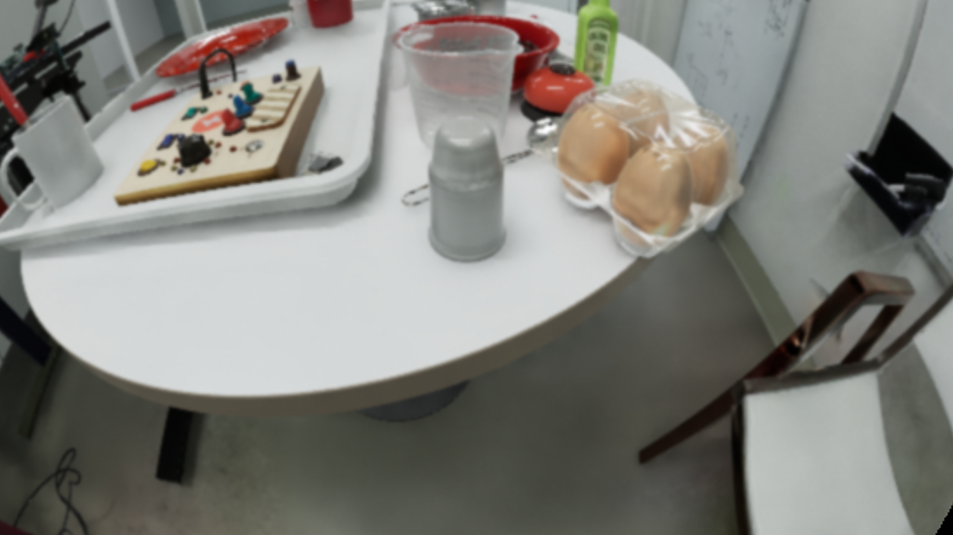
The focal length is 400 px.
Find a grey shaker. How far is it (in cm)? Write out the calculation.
Position in the image: (453, 230)
Endpoints: (467, 116), (467, 262)
Size in the image = 262 - 116 = 146 px
Physical size ≈ 7.7 cm
Distance = focal length × physical size / size in the image = 400 × 7.7 / 146 = 21.1 cm
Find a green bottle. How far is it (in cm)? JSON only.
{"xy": [591, 51], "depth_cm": 34.0}
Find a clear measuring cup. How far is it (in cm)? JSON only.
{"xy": [483, 82], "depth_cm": 24.1}
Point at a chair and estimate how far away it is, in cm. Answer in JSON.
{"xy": [826, 438], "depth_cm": 34.9}
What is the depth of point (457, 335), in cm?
18.6
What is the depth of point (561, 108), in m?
0.307
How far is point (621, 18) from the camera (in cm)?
151.1
